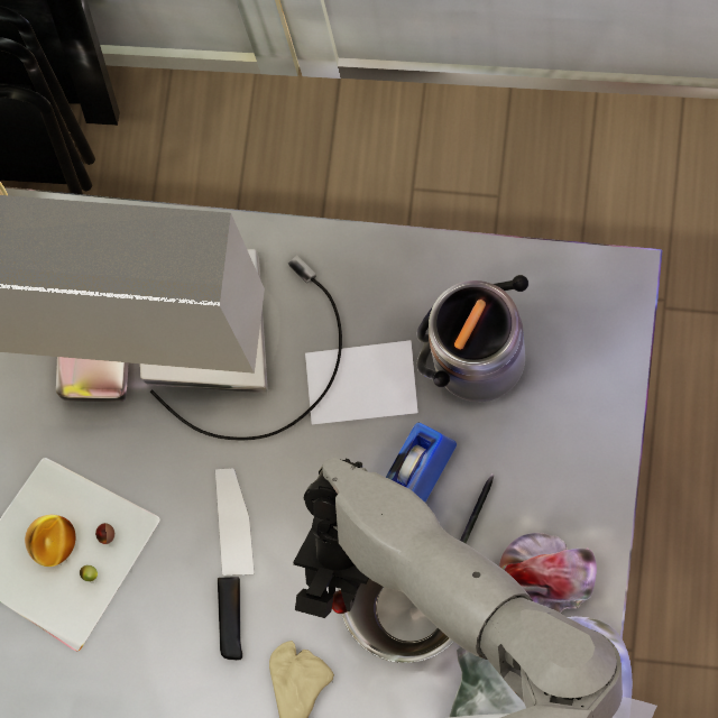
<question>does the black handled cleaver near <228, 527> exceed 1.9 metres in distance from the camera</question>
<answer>yep</answer>
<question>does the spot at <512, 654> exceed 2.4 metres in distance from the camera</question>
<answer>yep</answer>
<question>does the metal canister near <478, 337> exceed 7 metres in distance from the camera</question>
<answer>nope</answer>
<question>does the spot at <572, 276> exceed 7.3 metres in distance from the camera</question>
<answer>nope</answer>
